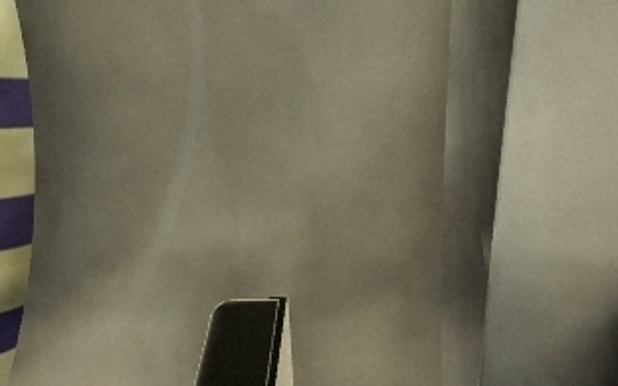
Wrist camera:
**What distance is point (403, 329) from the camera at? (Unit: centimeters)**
12.3 centimeters

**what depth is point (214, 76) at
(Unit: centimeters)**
11.8 centimeters

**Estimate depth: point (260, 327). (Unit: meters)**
0.095 meters

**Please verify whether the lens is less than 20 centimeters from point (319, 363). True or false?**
true

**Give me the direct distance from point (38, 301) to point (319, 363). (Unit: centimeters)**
3.5 centimeters

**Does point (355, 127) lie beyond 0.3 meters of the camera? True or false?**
false

